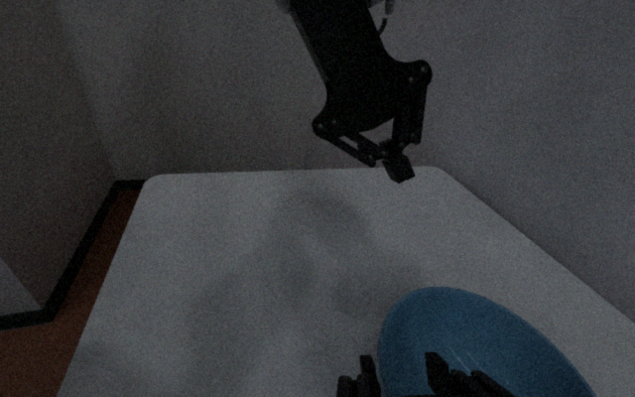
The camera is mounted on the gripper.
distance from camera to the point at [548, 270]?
15.3 inches.
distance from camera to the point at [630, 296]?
13.1 inches.
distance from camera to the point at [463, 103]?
21.8 inches.
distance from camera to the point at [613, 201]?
13.5 inches.
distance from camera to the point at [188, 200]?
16.3 inches.
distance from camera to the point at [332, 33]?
6.8 inches.
